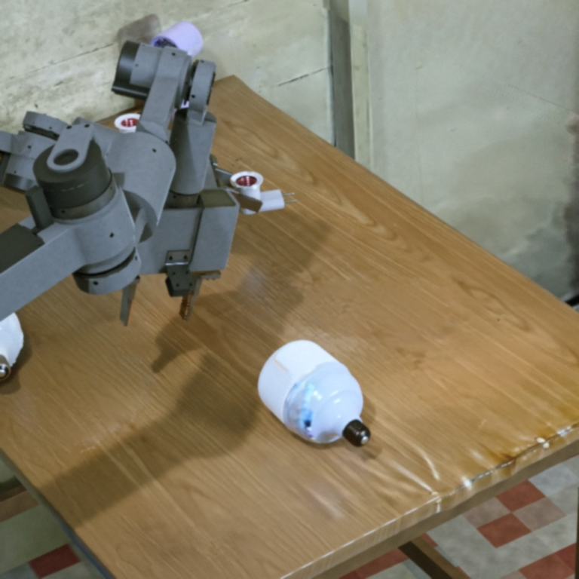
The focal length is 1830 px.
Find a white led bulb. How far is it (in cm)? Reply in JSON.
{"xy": [314, 379], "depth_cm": 206.1}
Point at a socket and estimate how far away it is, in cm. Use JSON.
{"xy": [245, 187], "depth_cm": 240.0}
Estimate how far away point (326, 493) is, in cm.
203.8
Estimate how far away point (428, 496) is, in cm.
202.4
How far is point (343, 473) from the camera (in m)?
2.064
